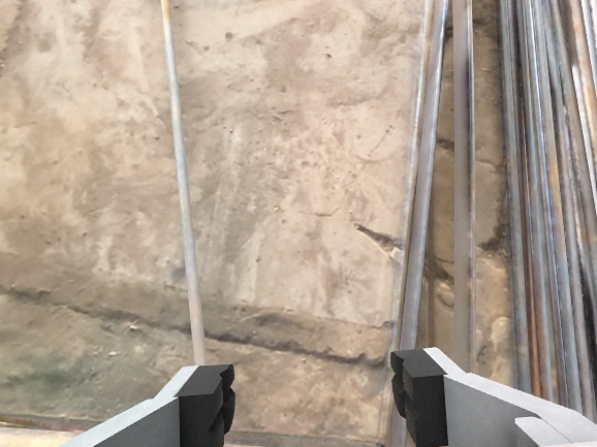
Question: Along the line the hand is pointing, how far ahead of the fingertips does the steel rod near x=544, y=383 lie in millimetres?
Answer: 200 mm

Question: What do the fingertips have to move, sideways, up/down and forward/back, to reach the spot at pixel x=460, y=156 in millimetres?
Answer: Right by 173 mm; up by 133 mm; forward by 187 mm

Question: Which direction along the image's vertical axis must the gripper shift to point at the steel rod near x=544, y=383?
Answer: Down

